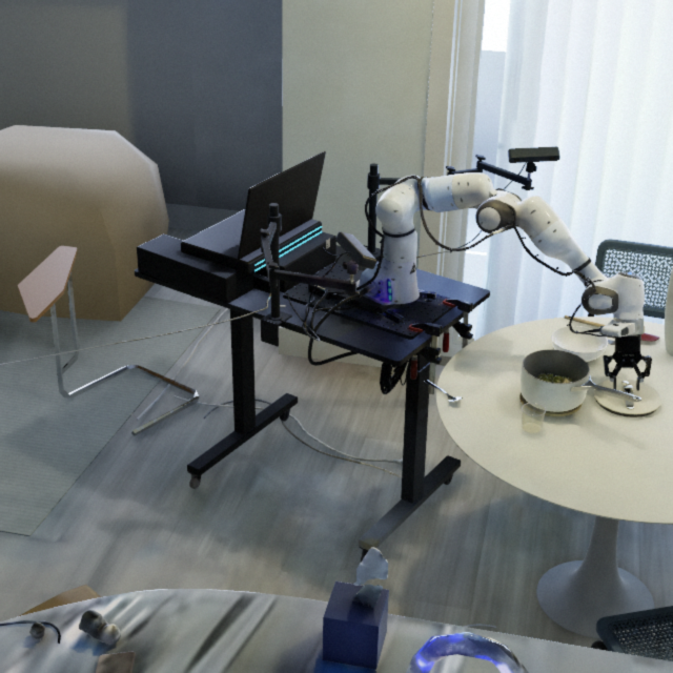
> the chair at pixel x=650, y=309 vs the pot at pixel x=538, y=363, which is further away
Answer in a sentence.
Comparing the pot at pixel x=538, y=363 and the chair at pixel x=650, y=309, the more distant object is the chair.
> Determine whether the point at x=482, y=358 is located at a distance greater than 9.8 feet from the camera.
Yes
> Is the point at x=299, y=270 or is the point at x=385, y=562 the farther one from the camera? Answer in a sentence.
Of the point at x=299, y=270 and the point at x=385, y=562, the one sitting further away is the point at x=299, y=270.
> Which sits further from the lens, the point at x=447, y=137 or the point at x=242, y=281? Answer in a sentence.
Of the point at x=242, y=281 and the point at x=447, y=137, the more distant from the viewpoint is the point at x=447, y=137.
